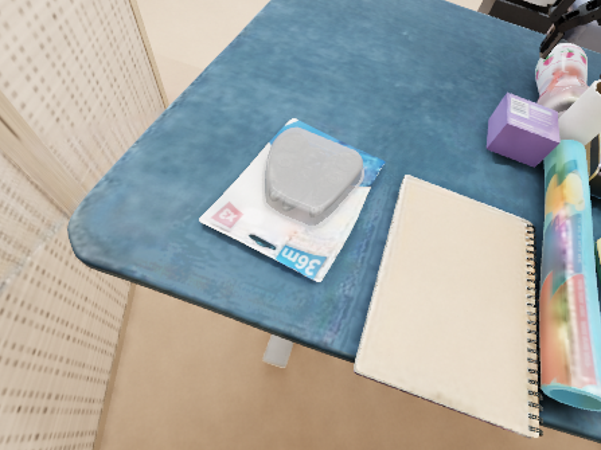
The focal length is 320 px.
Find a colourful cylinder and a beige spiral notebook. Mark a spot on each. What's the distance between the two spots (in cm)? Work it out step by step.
Colourful cylinder: at (576, 317), depth ≈ 26.7 cm
Beige spiral notebook: at (472, 340), depth ≈ 27.2 cm
Gap in the image plane ≈ 8.6 cm
Depth gap = 27.2 − 26.7 = 0.5 cm
Total distance = √(gap in the image plane² + depth gap²) = √(8.6² + 0.5²) = 8.6 cm
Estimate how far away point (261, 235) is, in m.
0.298
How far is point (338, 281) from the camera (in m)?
0.291
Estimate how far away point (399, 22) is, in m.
0.573
